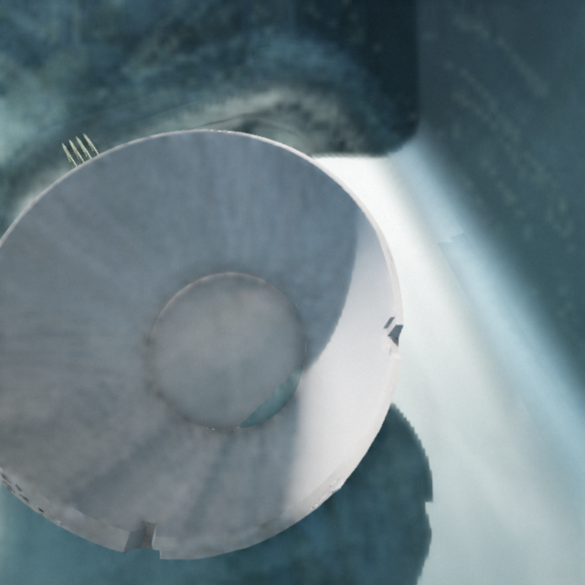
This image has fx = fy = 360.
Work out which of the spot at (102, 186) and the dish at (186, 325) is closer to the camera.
The spot at (102, 186) is closest.
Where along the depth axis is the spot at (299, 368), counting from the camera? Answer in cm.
It's 19.9 cm away.
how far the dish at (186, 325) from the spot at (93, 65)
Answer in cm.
I'd say 23.7 cm.
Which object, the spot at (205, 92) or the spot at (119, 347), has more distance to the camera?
The spot at (205, 92) is farther.
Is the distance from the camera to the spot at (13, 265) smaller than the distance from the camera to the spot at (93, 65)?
Yes.
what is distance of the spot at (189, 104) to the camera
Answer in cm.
Roughly 31.6 cm.
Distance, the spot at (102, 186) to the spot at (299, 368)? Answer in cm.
It's about 13.1 cm.
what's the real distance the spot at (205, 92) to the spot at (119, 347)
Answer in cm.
roughly 23.7 cm
